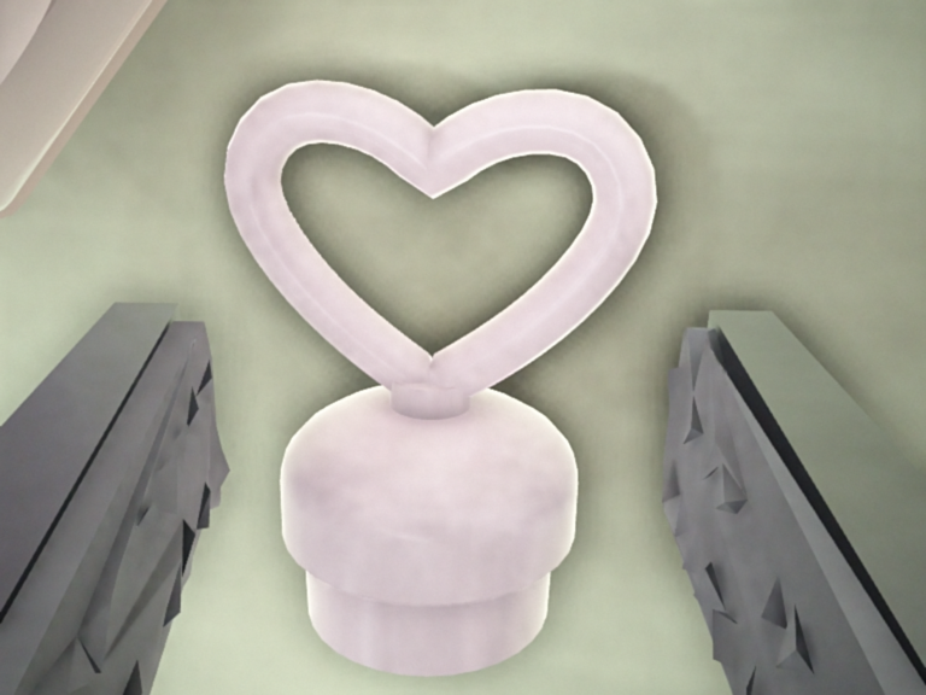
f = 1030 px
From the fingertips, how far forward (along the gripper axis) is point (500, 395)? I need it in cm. 0.5 cm.
